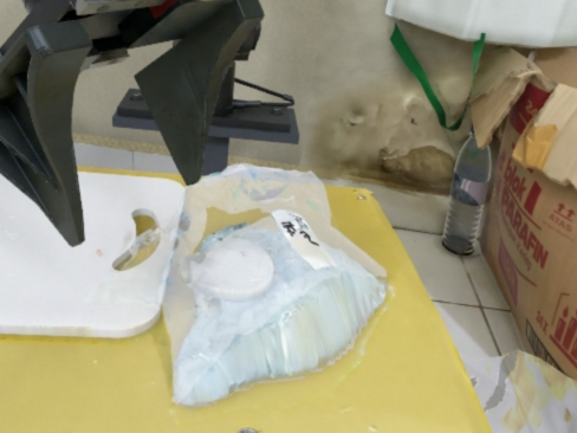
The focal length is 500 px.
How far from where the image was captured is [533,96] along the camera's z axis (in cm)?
57.2

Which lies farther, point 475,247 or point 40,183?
point 475,247

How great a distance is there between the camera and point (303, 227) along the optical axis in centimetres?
33.2

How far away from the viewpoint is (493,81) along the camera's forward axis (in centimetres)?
65.0

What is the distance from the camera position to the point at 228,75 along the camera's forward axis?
0.598 metres

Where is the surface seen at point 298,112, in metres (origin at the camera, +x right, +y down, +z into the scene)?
(0.018, -0.175, 0.844)

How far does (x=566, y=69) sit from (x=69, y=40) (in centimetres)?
78.7

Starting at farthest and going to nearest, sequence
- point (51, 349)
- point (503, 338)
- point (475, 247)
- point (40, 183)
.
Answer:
point (475, 247), point (503, 338), point (51, 349), point (40, 183)

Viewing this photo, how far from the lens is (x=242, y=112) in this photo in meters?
0.633

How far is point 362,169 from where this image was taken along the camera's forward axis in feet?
2.920

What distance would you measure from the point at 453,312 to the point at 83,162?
685 mm

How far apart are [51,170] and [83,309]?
0.124m

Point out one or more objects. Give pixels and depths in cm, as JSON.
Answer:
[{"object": "clear water bottle", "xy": [467, 218], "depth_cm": 84.9}]

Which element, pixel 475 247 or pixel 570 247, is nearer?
pixel 570 247

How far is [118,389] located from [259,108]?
0.442 m

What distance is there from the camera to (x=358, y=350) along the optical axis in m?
0.340

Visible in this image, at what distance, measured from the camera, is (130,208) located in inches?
17.24

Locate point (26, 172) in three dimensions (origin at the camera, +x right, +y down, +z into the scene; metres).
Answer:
(-0.132, -0.022, 0.254)
